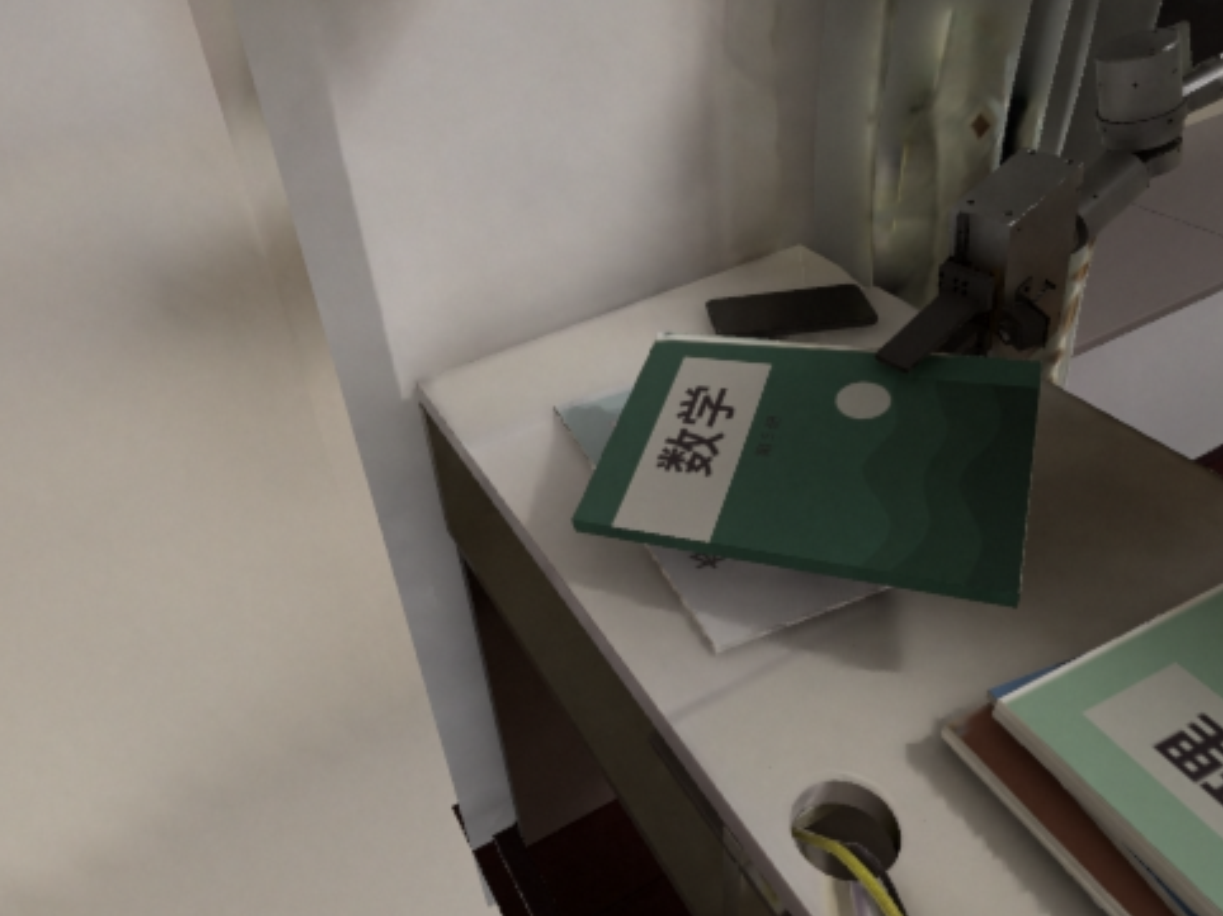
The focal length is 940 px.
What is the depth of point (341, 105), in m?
0.69
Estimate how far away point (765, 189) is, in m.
0.92
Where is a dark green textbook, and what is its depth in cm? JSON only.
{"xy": [805, 458], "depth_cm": 59.6}
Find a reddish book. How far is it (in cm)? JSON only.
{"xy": [1072, 838], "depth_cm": 43.6}
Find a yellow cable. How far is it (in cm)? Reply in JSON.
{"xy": [836, 848], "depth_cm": 46.3}
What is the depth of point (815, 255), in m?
0.96
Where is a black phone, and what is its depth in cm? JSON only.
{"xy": [724, 315], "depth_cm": 86.1}
